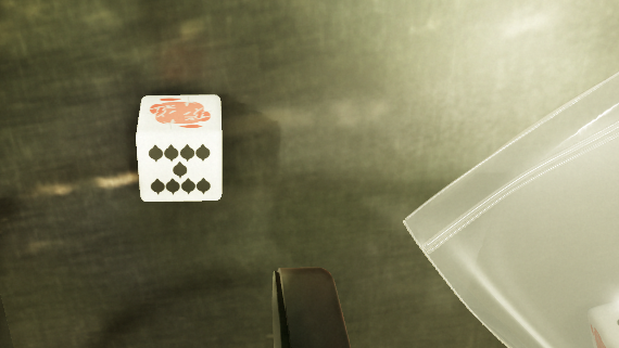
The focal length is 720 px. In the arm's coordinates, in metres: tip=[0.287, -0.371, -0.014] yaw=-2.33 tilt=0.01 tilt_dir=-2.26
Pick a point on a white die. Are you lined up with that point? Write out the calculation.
White die: at (168, 156)
Going straight down, the gripper lands at: (160, 139)
Gap right in the picture ≈ 0.001 m
Gap up in the picture ≈ -0.004 m
Picture right, in the arm's axes = (cos(yaw), sin(yaw)) = (cos(-2.33), sin(-2.33)) = (-0.688, -0.725)
Picture up, in the arm's axes = (-sin(yaw), cos(yaw)) = (0.725, -0.688)
Move = gap right * picture right + gap up * picture up = 0.001 * (-0.688, -0.725) + (-0.004) * (0.725, -0.688) = (-0.004, 0.002) m
Target = tip + move = (0.287, -0.371) + (-0.004, 0.002) = (0.283, -0.369) m
Length of the move = sqrt((-0.004)^2 + 0.002^2) = 0.004 m
Lined up (within 0.02 m)? 0.004 < 0.02, so yes
